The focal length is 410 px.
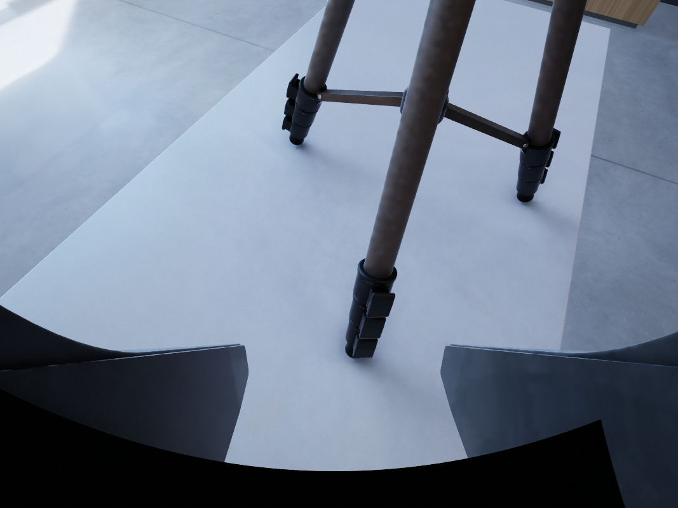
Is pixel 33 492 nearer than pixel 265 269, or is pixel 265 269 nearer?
pixel 33 492

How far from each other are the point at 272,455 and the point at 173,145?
1.072 feet

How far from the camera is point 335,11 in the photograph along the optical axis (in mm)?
296

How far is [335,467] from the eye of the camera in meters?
0.27

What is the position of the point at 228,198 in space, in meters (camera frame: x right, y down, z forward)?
(-0.108, -0.054, 0.397)

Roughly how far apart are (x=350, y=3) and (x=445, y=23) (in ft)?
0.49

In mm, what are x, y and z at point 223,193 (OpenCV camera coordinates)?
(-113, -59, 400)

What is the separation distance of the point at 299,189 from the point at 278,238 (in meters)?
0.06

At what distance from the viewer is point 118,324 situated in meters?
0.32

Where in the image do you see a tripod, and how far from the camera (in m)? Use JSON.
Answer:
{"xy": [437, 56], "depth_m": 0.181}

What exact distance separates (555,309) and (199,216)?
32.7 centimetres

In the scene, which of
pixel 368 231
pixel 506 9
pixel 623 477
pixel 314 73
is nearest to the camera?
pixel 623 477

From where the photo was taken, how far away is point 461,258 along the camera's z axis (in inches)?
14.81

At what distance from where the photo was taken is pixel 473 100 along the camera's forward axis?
520 mm

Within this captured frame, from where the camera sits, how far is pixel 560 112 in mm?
519

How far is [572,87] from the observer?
553mm

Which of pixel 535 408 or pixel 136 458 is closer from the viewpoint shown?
pixel 136 458

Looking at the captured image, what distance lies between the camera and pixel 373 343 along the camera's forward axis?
284mm
